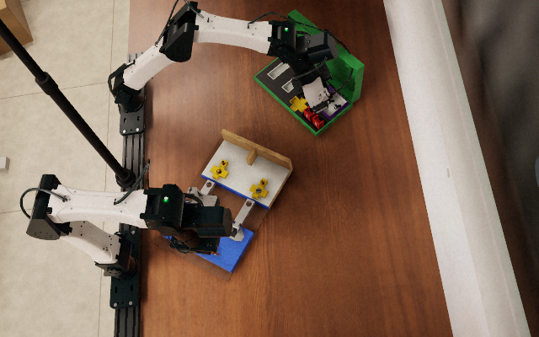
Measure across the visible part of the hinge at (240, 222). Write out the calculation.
Physical span ≈ 11.4 cm
Endpoints: (234, 240), (250, 199)
Apparent span = √((250 − 234)² + (240 − 199)²) = 44 px
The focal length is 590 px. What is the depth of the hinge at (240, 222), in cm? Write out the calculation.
Distance from the camera = focal length × physical span / apparent span = 590 × 11.4 / 44 = 152.9 cm
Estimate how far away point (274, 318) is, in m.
1.41
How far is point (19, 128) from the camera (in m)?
2.70
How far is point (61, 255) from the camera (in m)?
2.39
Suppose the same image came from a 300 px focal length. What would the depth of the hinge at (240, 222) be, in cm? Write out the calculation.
Distance from the camera = focal length × physical span / apparent span = 300 × 11.4 / 44 = 77.7 cm
